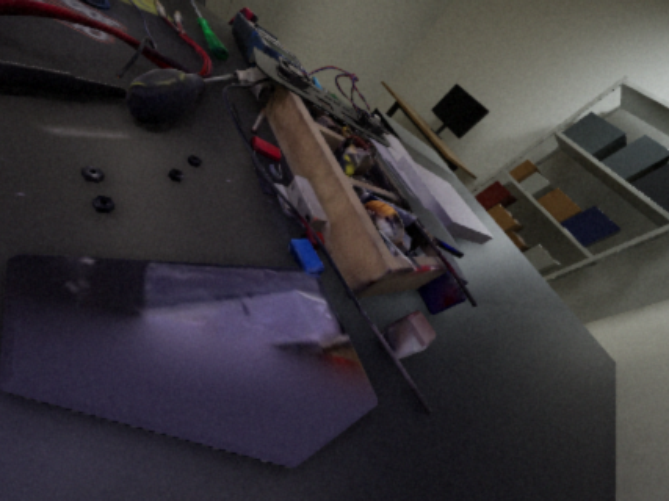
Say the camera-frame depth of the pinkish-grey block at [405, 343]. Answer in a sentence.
The pinkish-grey block at [405, 343] is at a depth of 18cm.
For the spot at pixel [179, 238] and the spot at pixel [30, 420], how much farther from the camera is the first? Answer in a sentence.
Along the viewing axis, the spot at pixel [179, 238] lies beyond the spot at pixel [30, 420] by 7cm.
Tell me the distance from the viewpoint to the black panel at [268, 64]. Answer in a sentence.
The black panel at [268, 64] has a depth from the camera of 26cm.
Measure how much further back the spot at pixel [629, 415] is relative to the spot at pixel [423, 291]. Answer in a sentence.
Relative to the camera, the spot at pixel [629, 415] is deeper than the spot at pixel [423, 291] by 19cm.
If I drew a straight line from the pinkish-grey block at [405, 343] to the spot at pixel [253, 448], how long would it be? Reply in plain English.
Straight-line distance, the pinkish-grey block at [405, 343] to the spot at pixel [253, 448]: 12cm.
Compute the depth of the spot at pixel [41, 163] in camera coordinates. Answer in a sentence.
From the lens, the spot at pixel [41, 163] is about 10cm away.
